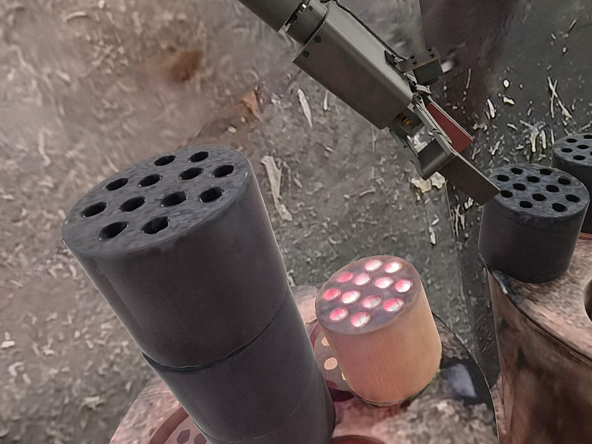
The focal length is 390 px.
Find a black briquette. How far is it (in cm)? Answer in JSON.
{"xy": [546, 214], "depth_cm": 38.2}
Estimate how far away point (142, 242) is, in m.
0.18
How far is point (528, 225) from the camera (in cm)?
38.8
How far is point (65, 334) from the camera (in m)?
0.57
